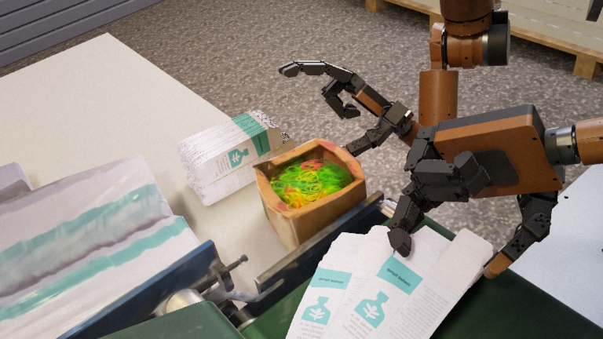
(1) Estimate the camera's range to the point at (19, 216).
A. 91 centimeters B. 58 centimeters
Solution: A. 91 centimeters
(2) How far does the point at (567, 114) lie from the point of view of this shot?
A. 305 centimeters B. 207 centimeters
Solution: B. 207 centimeters
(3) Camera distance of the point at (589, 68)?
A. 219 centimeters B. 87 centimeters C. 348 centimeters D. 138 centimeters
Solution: A. 219 centimeters
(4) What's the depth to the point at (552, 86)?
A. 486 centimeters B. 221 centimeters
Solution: B. 221 centimeters
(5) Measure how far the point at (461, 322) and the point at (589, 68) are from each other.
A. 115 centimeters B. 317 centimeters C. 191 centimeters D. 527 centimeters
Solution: C. 191 centimeters
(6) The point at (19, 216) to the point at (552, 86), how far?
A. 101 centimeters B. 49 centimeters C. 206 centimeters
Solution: C. 206 centimeters
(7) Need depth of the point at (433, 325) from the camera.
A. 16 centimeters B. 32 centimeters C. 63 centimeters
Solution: C. 63 centimeters
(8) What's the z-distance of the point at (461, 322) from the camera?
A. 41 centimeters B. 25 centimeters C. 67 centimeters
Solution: C. 67 centimeters
